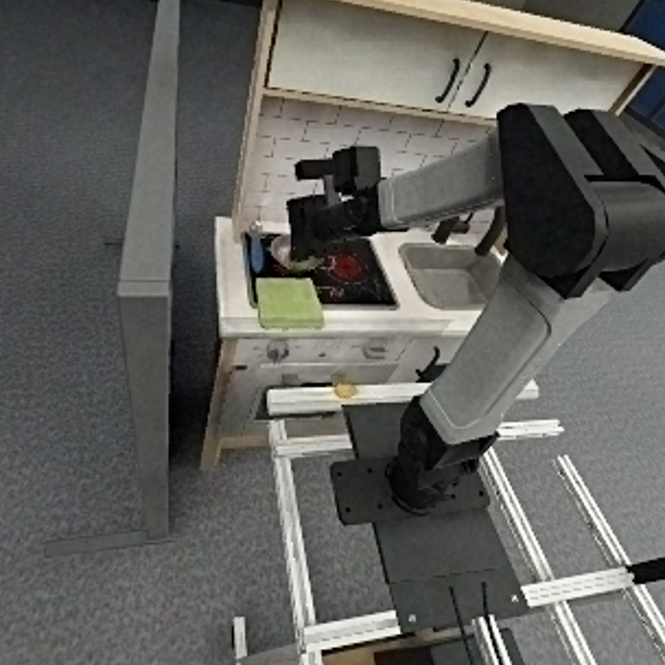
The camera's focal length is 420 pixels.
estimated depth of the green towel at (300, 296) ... 72 cm
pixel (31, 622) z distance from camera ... 86 cm
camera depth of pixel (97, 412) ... 113 cm
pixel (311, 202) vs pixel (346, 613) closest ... pixel (311, 202)
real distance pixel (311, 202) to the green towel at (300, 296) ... 16 cm
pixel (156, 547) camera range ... 101 cm
